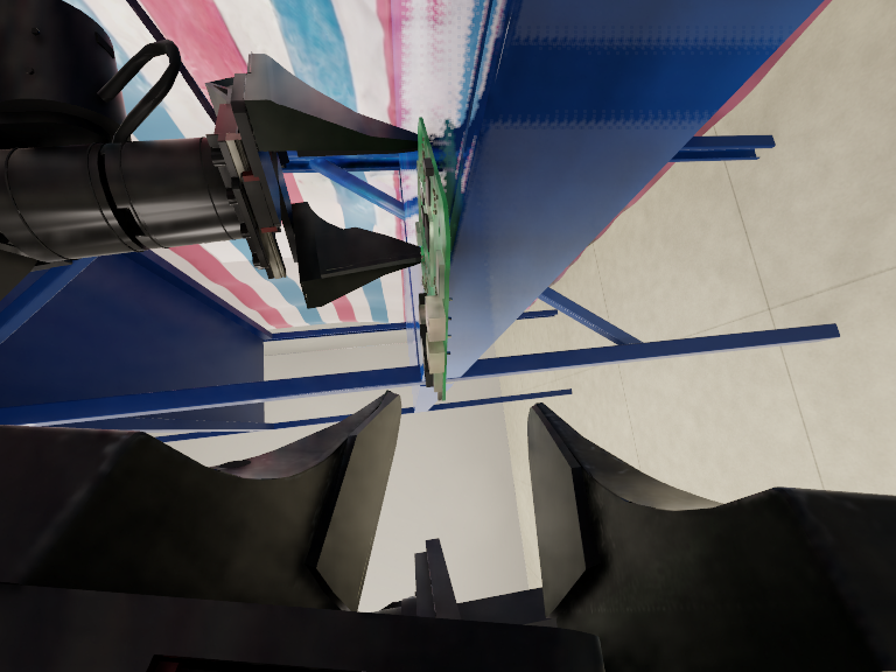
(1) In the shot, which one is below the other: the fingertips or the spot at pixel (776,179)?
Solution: The fingertips.
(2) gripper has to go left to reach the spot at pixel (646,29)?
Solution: No.
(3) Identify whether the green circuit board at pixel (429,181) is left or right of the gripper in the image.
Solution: left
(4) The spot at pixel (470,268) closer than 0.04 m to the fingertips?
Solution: No.
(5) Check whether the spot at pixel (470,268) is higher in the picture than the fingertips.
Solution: Yes.
